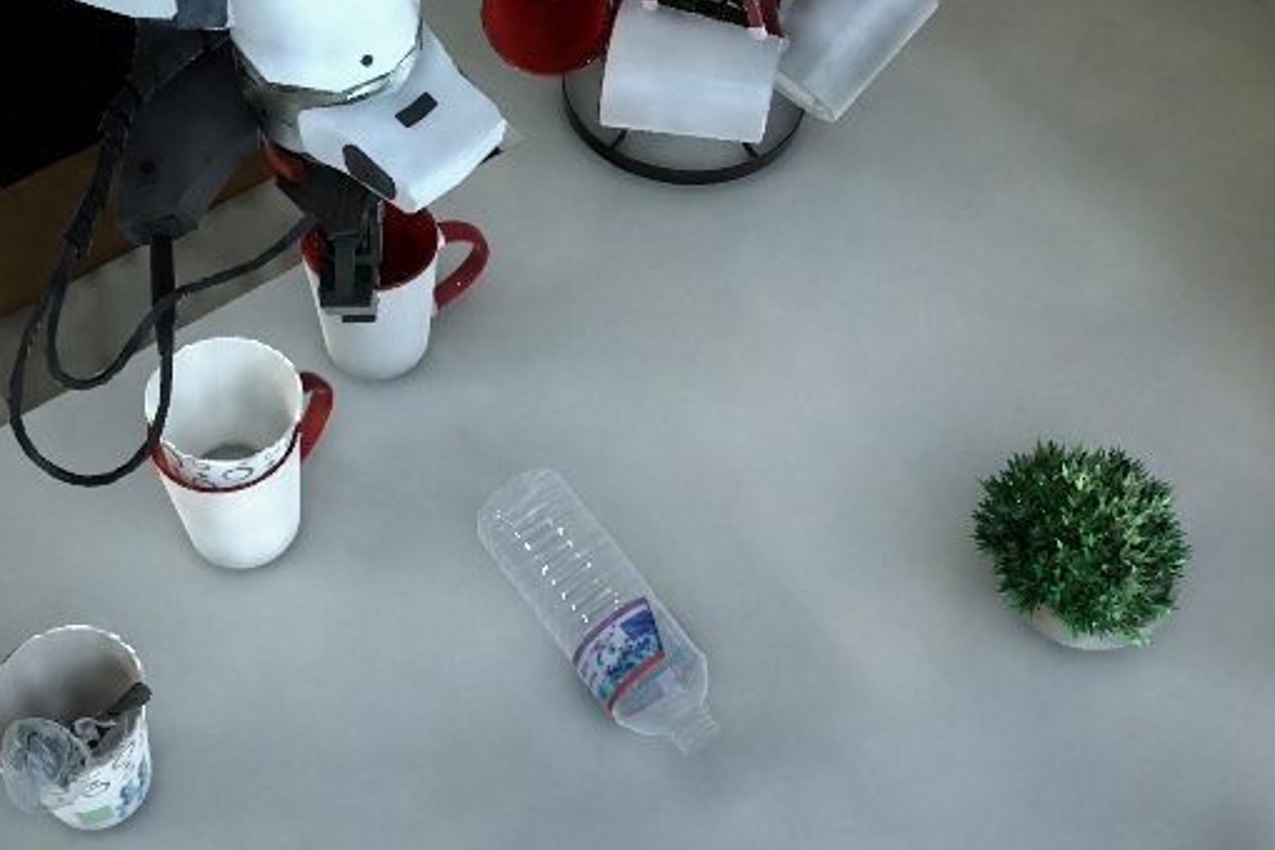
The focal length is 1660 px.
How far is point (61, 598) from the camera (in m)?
1.032
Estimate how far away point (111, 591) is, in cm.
103.6
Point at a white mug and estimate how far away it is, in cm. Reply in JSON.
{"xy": [266, 531], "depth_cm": 101.5}
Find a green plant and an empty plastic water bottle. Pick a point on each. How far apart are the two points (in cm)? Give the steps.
Green plant: at (1096, 571), depth ≈ 96.2 cm
Empty plastic water bottle: at (651, 663), depth ≈ 94.7 cm
Difference in the image plane ≈ 26.4 cm
Depth difference = 96.2 - 94.7 = 1.5 cm
Total distance = √(difference in the image plane² + depth difference²) = √(26.4² + 1.5²) = 26.4 cm
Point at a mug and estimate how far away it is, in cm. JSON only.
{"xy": [563, 3], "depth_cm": 123.8}
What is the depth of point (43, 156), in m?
2.215
